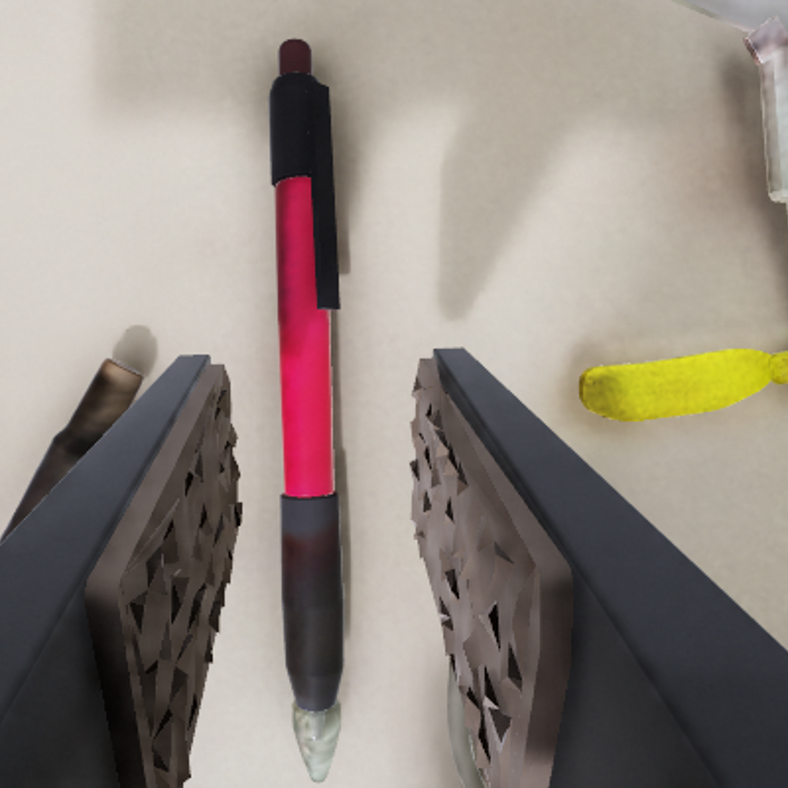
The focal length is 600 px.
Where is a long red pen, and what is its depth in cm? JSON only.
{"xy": [288, 117], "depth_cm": 11.1}
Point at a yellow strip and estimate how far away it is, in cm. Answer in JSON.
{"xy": [714, 383], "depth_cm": 12.0}
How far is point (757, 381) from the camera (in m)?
0.120
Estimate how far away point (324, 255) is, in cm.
11.0
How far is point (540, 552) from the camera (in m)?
0.037
